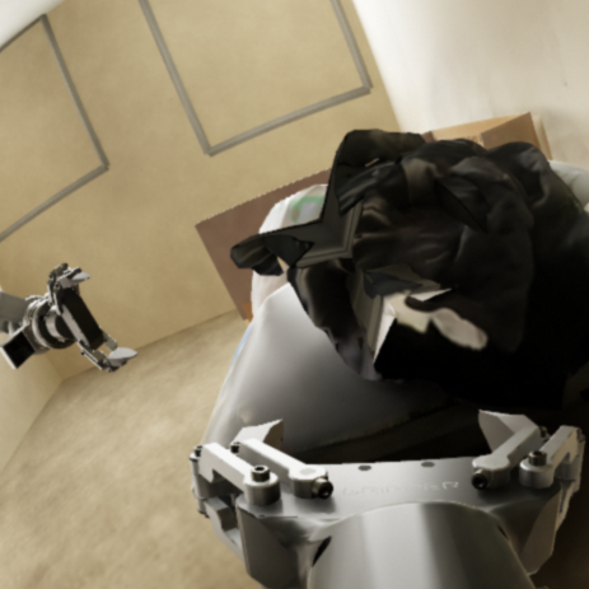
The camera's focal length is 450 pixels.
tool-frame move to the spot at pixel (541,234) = Right 5.5 inches, up 4.3 inches, forward 4.8 inches
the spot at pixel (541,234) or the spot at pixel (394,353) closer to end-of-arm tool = The spot at pixel (394,353)
